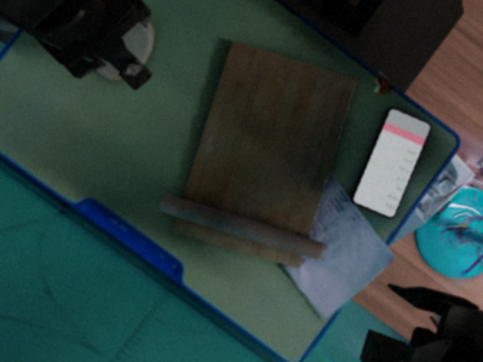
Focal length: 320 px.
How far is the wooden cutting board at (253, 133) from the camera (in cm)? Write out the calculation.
Physical span ≈ 19.7 cm
Endpoints: (207, 119), (332, 158)
Span in the image = √((332 − 207)² + (158 − 119)²) = 131 px
Depth = focal length × physical span / span in the image = 320 × 19.7 / 131 = 48.1 cm
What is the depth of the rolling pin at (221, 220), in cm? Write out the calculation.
Physical span ≈ 24.2 cm
Endpoints: (159, 201), (322, 251)
Span in the image = √((322 − 159)² + (251 − 201)²) = 170 px
Depth = focal length × physical span / span in the image = 320 × 24.2 / 170 = 45.6 cm
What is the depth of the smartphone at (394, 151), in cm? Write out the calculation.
Physical span ≈ 16.2 cm
Endpoints: (370, 211), (410, 115)
Span in the image = √((410 − 370)² + (211 − 115)²) = 104 px
Depth = focal length × physical span / span in the image = 320 × 16.2 / 104 = 49.8 cm
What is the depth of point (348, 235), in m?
0.503
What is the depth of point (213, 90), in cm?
49.9
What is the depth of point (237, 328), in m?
0.495
